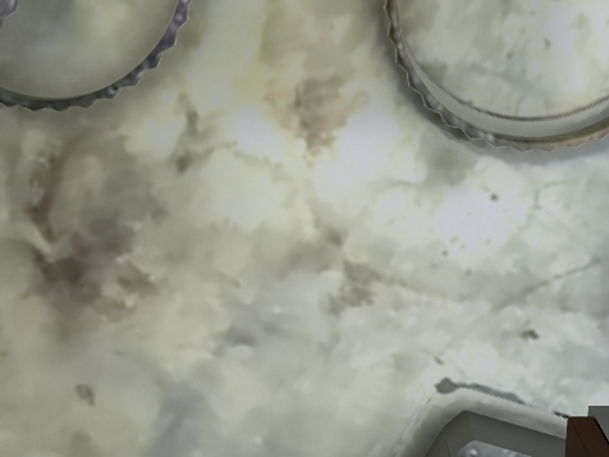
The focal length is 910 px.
The estimated depth of the spot at <571, 456> from the camera is 11.5cm.
The spot at <58, 100> lies at roughly 18.4cm from the camera.
The camera is separated from the spot at <506, 449> by 19.7cm.
In the real scene, the spot at <51, 97> and the spot at <571, 456> are separated by 12.5cm, point to point.
The distance between the camera and the spot at <395, 56> comes out to 18.3cm.
In camera coordinates, the spot at <482, 136> has a depth of 18.4cm.
The distance from the camera to the spot at <173, 39> is 18.1cm.
